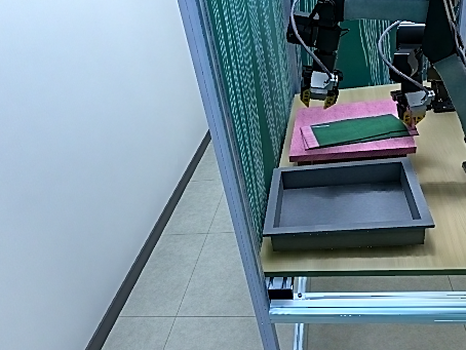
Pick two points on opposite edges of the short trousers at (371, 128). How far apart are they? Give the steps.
Physical size ≈ 32.4 cm
Opposite edges: (301, 138), (414, 123)
Size in pixels = √((414 - 301)² + (138 - 123)²) = 114 px
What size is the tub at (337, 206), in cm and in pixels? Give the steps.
Physical size ≈ 36.1 cm
Opposite edges: (267, 207), (425, 200)
Size in pixels = √((425 - 267)² + (207 - 200)²) = 158 px
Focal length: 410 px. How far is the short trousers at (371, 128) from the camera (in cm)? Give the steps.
Distance = focal length × physical size / size in pixels = 410 × 32.4 / 114 = 116.5 cm
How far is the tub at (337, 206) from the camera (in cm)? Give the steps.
Distance = focal length × physical size / size in pixels = 410 × 36.1 / 158 = 93.7 cm
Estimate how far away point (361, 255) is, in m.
0.884
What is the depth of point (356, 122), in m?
1.251
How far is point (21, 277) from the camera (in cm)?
135.5
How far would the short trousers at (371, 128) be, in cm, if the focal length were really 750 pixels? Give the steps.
Distance = focal length × physical size / size in pixels = 750 × 32.4 / 114 = 213.2 cm
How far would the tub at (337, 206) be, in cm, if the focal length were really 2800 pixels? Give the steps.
Distance = focal length × physical size / size in pixels = 2800 × 36.1 / 158 = 639.7 cm
